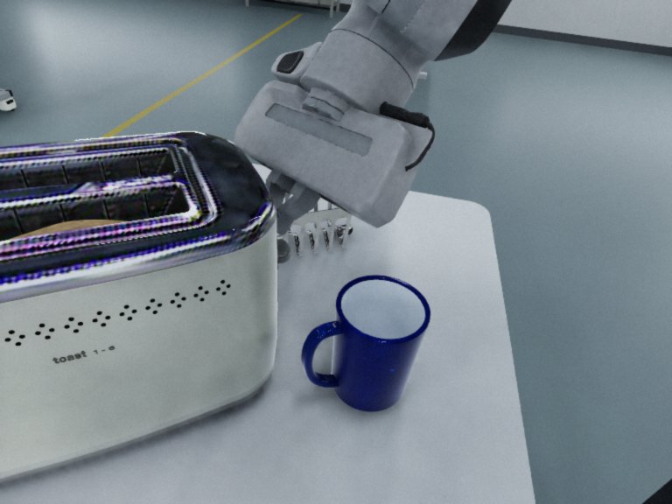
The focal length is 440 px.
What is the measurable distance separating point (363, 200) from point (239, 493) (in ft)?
0.75

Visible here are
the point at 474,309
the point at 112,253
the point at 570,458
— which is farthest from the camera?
the point at 570,458

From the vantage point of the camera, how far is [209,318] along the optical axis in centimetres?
28.1

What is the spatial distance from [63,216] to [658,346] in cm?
166.4

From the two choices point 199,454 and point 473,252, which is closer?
point 199,454

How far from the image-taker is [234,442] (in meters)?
0.35

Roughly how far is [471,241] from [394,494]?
357mm

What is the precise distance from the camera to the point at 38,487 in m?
0.31

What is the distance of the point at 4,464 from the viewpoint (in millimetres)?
287

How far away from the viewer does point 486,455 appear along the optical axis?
0.36 m

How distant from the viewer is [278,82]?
1.345 ft

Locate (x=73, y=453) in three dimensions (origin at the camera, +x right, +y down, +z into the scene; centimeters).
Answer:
(-18.2, 14.0, 30.6)

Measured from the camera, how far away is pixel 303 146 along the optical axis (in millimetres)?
373

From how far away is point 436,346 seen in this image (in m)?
0.44

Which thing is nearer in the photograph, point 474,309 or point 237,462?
point 237,462

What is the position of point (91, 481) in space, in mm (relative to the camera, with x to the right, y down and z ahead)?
(-175, 164, 315)

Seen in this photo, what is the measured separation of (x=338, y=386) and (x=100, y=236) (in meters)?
0.22
